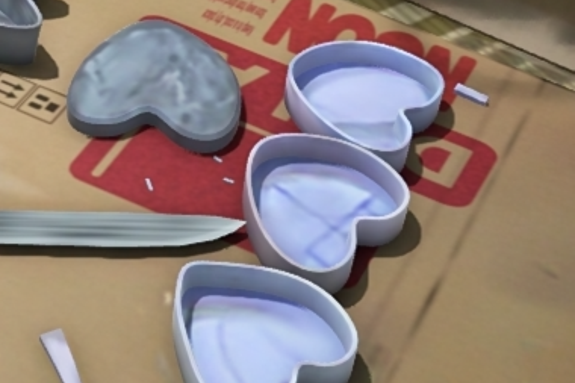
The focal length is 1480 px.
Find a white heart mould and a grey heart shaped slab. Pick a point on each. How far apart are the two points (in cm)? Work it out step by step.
White heart mould: pixel (338, 94), depth ~ 76.9 cm
Grey heart shaped slab: pixel (142, 71), depth ~ 76.8 cm
Gap across the image ~ 10.2 cm
Depth gap = 76.9 - 76.8 = 0.1 cm
Total distance = sqrt(gap across the image**2 + depth gap**2) = sqrt(10.2**2 + 0.1**2) = 10.2 cm
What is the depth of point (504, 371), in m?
0.643
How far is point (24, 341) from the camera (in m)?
0.646
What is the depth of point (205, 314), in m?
0.655
